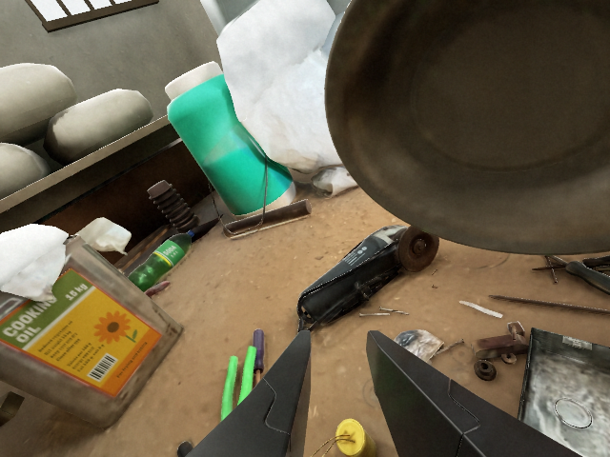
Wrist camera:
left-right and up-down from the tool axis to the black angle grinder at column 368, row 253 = right: 0.112 m, down: 0.141 m
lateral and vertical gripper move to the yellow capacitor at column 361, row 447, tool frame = right: 0.051 m, down: 0.257 m
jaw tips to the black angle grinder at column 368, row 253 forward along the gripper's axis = 0.391 m
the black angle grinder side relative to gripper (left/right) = right
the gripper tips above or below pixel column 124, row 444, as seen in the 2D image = above
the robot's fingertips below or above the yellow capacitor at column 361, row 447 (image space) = above
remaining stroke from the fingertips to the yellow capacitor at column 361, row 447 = 0.118 m
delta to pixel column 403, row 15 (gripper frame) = right: 0.015 m, up: 0.107 m, forward: 0.005 m
